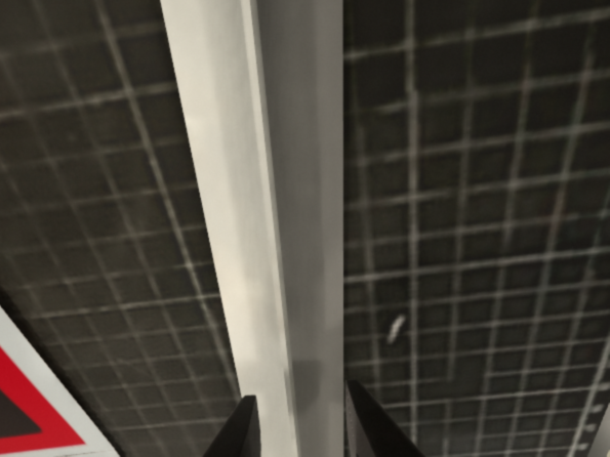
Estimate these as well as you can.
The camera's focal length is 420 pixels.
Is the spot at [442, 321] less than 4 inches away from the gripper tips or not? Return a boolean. True
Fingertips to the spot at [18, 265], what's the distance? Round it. ~3 inches
